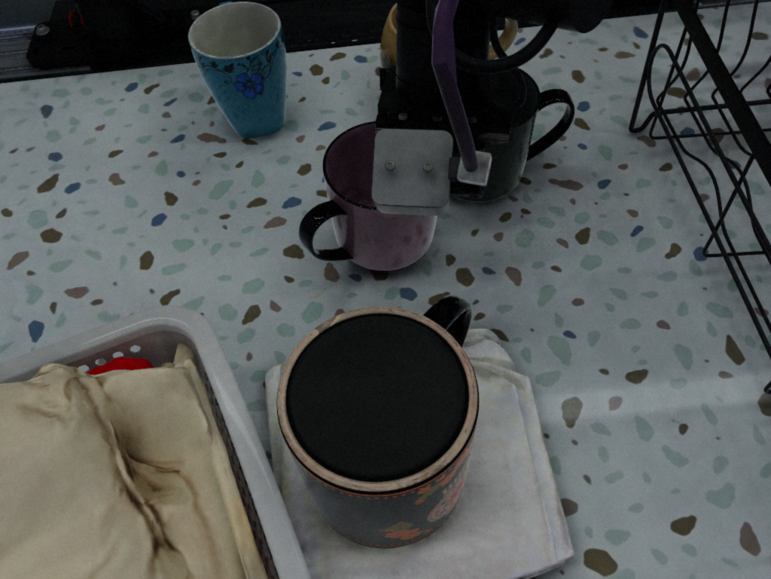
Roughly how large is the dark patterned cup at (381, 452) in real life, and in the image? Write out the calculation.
Physical span ≈ 14.2 cm
Edge pixels: (370, 306), (389, 548)
Apparent span = √((389 − 370)² + (548 − 306)²) = 243 px
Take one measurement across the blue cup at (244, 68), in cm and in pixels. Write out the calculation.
Physical span ≈ 7.6 cm
Edge pixels: (203, 79), (285, 58)
Apparent span = √((285 − 203)² + (79 − 58)²) = 85 px
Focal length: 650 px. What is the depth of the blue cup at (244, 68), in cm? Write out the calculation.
Distance from the camera = focal length × physical span / apparent span = 650 × 7.6 / 85 = 58.1 cm
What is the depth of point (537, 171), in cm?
60.3
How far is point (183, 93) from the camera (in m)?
0.69
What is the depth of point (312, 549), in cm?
39.1
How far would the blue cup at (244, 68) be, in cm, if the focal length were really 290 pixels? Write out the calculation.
Distance from the camera = focal length × physical span / apparent span = 290 × 7.6 / 85 = 25.9 cm
